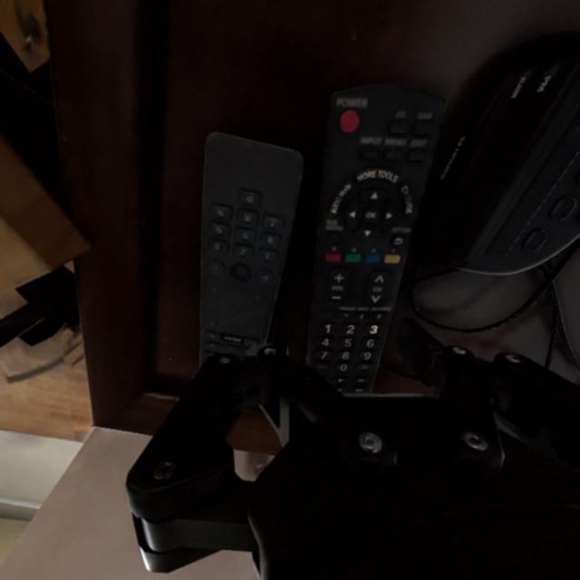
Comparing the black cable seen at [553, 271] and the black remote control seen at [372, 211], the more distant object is the black cable.
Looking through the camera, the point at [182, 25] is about 0.12 m away.
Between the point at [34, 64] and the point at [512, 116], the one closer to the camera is the point at [512, 116].
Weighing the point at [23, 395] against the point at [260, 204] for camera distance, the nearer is the point at [260, 204].
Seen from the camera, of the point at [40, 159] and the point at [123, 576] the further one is the point at [123, 576].
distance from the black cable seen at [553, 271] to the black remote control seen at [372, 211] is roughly 0.12 m
